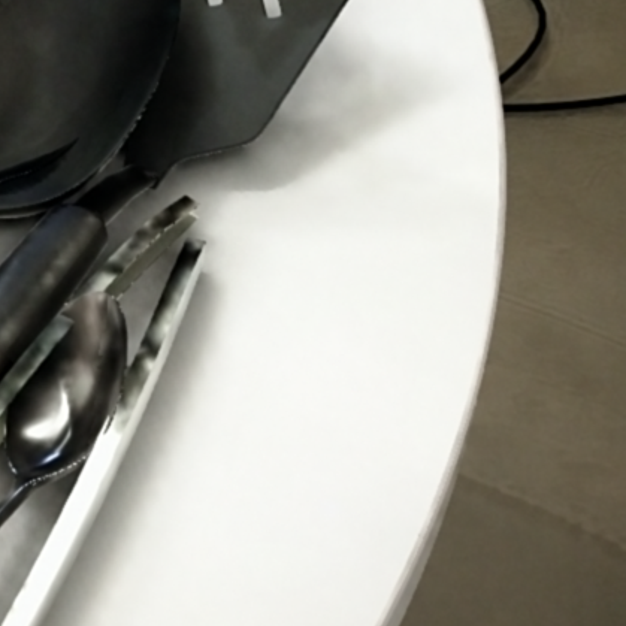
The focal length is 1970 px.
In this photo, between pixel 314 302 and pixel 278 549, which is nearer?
pixel 278 549

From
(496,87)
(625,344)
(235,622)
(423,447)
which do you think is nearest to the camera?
(235,622)

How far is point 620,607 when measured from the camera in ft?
4.551

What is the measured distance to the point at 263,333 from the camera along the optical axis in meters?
0.589

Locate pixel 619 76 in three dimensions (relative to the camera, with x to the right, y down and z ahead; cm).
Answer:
(27.1, -20.9, 173.3)

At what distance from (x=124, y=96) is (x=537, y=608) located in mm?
843

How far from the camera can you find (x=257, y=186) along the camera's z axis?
0.627 meters

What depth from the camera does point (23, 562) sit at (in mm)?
534

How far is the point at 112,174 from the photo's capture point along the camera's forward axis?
0.610m

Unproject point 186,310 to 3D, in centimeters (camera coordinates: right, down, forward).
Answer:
(-3.8, -0.1, 59.3)

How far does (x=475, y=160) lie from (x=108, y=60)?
0.405ft

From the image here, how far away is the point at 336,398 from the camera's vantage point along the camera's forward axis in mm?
576

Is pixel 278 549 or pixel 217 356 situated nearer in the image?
pixel 278 549

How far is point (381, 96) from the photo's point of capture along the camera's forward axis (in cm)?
65.7

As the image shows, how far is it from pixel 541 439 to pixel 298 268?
89.2 cm

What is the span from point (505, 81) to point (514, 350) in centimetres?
30.1

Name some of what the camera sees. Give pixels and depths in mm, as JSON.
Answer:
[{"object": "steel spoon", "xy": [94, 351], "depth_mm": 560}]

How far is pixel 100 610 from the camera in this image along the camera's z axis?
0.526m
